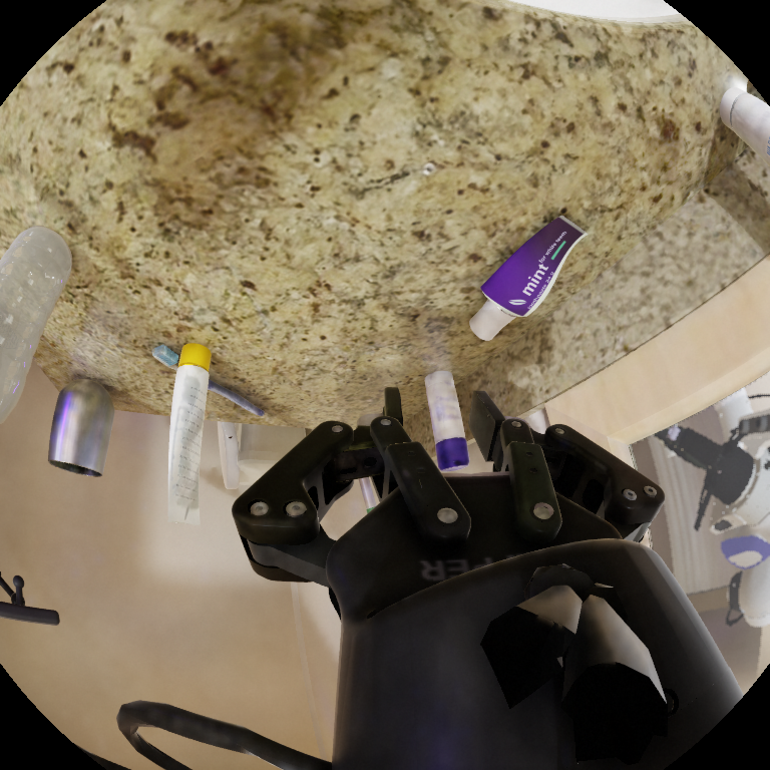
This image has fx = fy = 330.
the white tube at (182, 485) horizontal offset from tool tip: Left 0.189 m
point (584, 421) forward separation from the jaw tips along the approach axis: 0.064 m
in-plane offset from the gripper's centerline to the toothpaste tube at (546, 248): Right 0.093 m / up 0.089 m
the silver container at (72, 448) up/down offset (gripper frame): Down 0.081 m
fingertip plane to the silver container: 0.044 m
